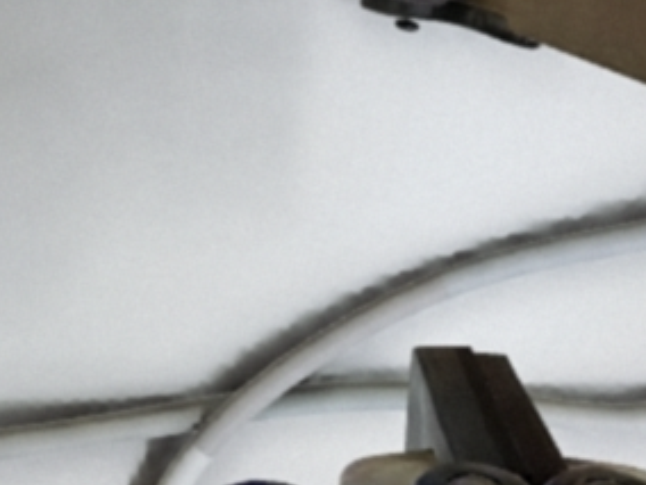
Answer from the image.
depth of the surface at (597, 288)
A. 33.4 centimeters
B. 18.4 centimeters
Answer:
A.
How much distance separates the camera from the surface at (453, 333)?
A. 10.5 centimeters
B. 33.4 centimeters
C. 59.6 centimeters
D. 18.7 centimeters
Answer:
B.
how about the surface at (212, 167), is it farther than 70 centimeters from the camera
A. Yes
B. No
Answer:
B.
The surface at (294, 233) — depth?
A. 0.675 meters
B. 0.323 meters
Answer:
B.
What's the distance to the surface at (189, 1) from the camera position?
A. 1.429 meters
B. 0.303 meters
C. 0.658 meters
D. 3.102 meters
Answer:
B.
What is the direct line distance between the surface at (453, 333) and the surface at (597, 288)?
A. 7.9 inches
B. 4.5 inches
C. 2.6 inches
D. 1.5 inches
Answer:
D.
